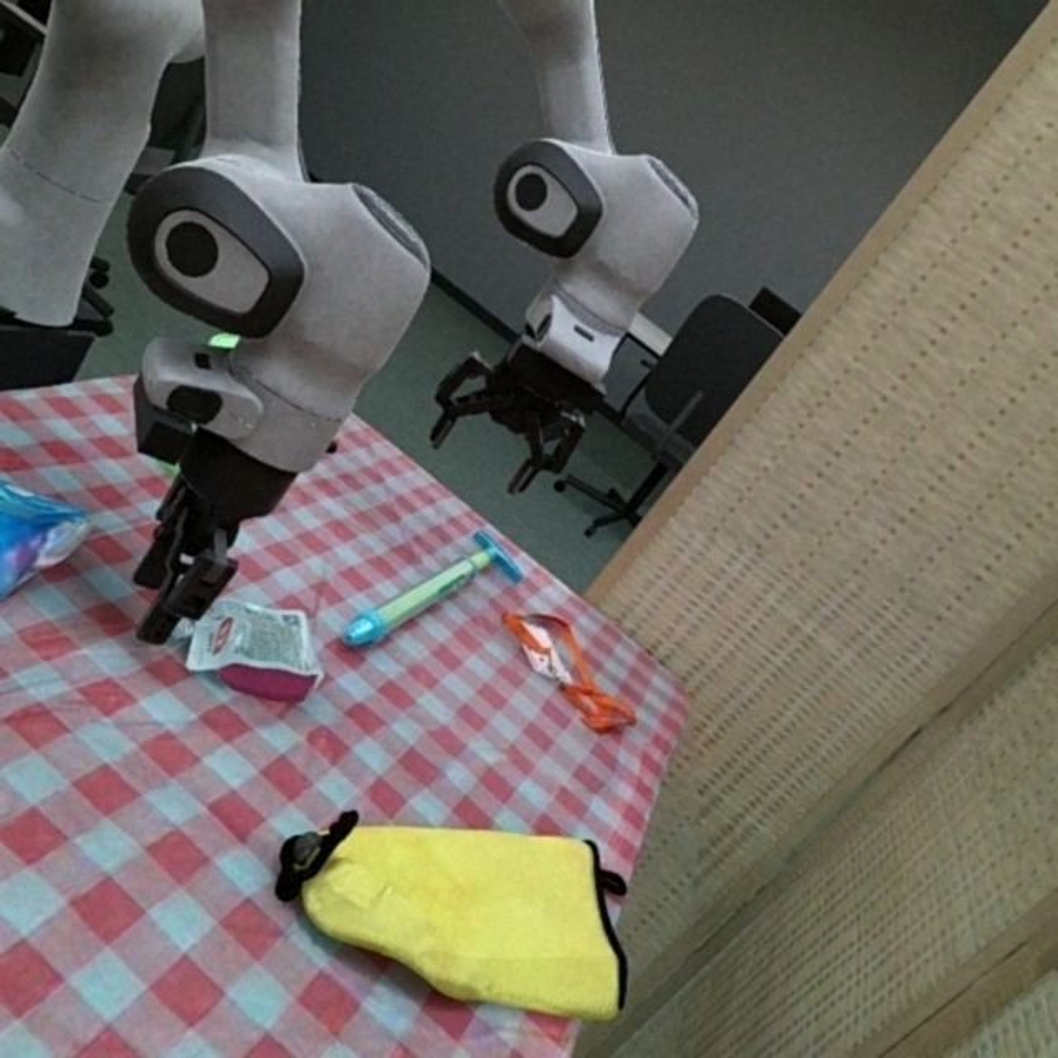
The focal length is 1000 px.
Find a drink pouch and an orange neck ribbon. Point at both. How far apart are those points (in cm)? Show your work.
Drink pouch: pixel (258, 670), depth ≈ 76.2 cm
Orange neck ribbon: pixel (602, 723), depth ≈ 107.1 cm
Difference across the image ≈ 30.1 cm
Depth difference = 107.1 − 76.2 = 30.9 cm
Straight-line distance = √(difference across the image² + depth difference²) = √(30.1² + 30.9²) = 43.1 cm
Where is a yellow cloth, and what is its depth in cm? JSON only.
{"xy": [513, 908], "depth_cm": 71.9}
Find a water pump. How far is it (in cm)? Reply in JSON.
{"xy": [371, 627], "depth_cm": 90.8}
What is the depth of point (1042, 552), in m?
1.203
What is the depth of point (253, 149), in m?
0.693
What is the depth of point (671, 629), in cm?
134.2
